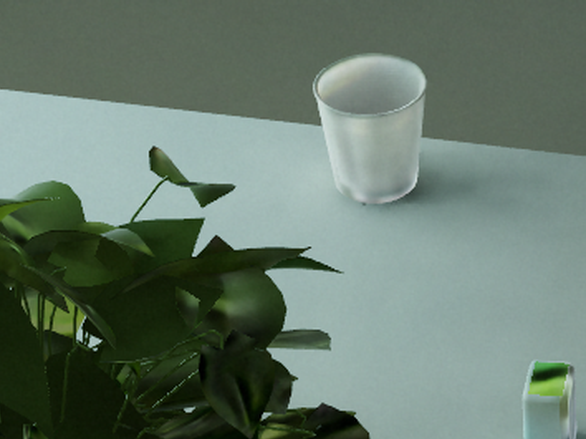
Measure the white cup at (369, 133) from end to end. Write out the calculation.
Actual size ≈ 11.0 cm
Endpoints: (369, 53), (369, 203)
Size in the image = 203 - 53 = 150 px
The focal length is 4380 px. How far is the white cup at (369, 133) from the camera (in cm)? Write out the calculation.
Distance = focal length * actual size / size in the image = 4380 * 11.0 / 150 = 321.2 cm
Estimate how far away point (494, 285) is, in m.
3.086
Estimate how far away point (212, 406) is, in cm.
257.8
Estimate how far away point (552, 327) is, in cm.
304.4
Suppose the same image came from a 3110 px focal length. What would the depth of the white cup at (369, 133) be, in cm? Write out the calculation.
Distance = focal length * actual size / size in the image = 3110 * 11.0 / 150 = 228.1 cm
